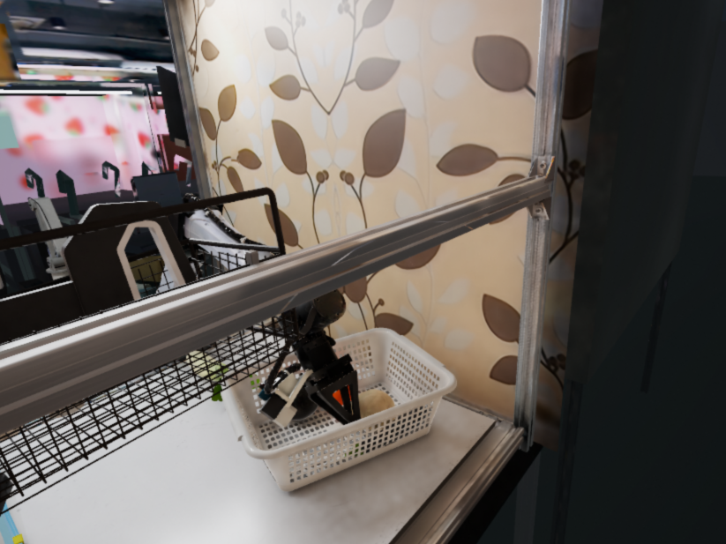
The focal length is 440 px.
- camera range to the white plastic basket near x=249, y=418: 78.1 centimetres
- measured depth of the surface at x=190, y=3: 116.2 centimetres
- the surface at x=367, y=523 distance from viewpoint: 58.3 centimetres
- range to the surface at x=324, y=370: 65.3 centimetres
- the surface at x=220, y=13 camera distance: 108.9 centimetres
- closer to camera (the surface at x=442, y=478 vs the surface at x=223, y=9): the surface at x=442, y=478
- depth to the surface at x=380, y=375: 89.9 centimetres
